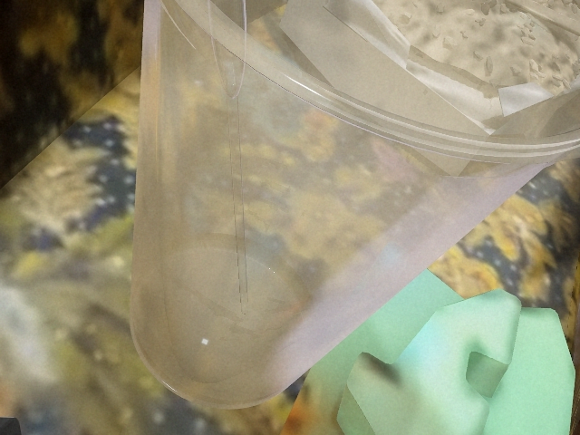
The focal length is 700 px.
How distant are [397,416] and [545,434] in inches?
2.34

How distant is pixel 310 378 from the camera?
186mm

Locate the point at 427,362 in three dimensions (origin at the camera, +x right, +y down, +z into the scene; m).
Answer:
(0.035, 0.037, 0.180)

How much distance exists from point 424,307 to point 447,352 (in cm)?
3.2

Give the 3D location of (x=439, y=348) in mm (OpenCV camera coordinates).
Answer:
(39, 34, 184)

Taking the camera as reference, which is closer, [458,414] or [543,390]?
[458,414]

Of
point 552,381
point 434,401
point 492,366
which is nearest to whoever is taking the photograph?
point 434,401

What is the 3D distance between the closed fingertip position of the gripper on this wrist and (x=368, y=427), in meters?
0.06

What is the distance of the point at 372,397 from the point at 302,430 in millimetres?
21

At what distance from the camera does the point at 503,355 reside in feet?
0.63

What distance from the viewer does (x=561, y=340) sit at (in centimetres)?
22.6

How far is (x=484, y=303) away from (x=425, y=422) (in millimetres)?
47

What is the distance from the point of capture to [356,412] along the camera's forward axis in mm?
170

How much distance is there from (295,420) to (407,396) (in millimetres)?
29

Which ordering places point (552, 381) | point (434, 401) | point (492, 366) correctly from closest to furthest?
1. point (434, 401)
2. point (492, 366)
3. point (552, 381)

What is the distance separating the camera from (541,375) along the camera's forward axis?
0.700 feet

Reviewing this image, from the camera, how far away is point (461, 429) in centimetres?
17.3

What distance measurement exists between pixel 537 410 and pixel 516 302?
3.3 centimetres

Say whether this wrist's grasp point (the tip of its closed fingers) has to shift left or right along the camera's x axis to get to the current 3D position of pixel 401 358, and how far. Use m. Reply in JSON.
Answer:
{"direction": "right", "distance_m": 0.027}

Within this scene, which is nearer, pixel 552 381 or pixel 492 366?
pixel 492 366

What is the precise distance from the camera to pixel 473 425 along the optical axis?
6.89 inches

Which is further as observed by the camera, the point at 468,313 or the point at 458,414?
the point at 468,313

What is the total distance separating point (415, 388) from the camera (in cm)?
17.3

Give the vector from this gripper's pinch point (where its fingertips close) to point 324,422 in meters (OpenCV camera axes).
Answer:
(0.008, 0.016, 0.069)

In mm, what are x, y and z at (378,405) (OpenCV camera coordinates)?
(21, 45, 169)

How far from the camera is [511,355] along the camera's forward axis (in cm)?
19.3
